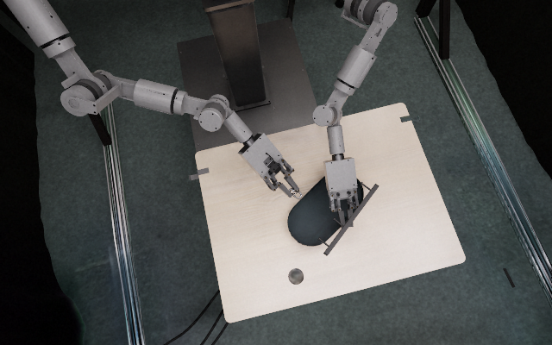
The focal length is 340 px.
Question: Please tell me the depth of point <515, 25> as seen from the camera.
[1] 1.75 m [2] 0.94 m
Answer: 1

Question: distance camera point <26, 214>
[1] 0.50 m [2] 0.93 m [3] 0.27 m [4] 1.73 m
Answer: 4

Question: Compare the depth of point <83, 199> and point <268, 184>; which is closer to the camera?
[1] point <268, 184> [2] point <83, 199>
Answer: 1

Question: I want to know how far point <63, 118> is from the camera.
[1] 4.38 m [2] 2.02 m [3] 2.98 m [4] 6.44 m
Answer: 2

Question: Tell me the distance from the viewpoint to point <141, 148>.
[1] 3.50 m [2] 1.95 m [3] 6.27 m [4] 1.09 m
Answer: 2

Question: i need the depth for point <72, 265>
[1] 1.78 m [2] 2.75 m
Answer: 1

Question: Please give distance of point <141, 148> from point <26, 214>.
[1] 0.64 m [2] 0.30 m [3] 0.14 m [4] 1.37 m
Answer: 1

